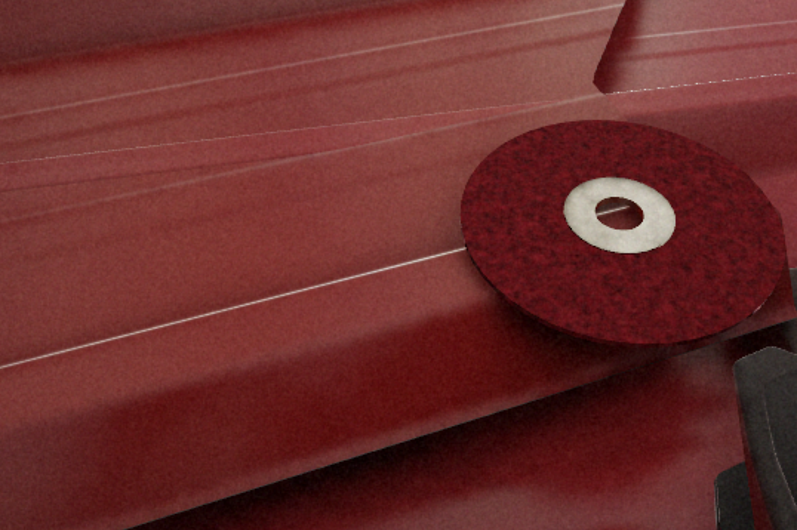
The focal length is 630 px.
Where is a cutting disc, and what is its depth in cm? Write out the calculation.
Location: (621, 279)
Opposite edges: (462, 193), (780, 273)
Size in the image = √((780 − 462)² + (273 − 193)²) = 328 px
Actual size ≈ 10.3 cm
Depth = focal length × actual size / size in the image = 630 × 10.3 / 328 = 19.8 cm
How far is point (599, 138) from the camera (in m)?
0.231
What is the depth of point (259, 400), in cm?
17.7
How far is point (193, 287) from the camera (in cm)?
22.5
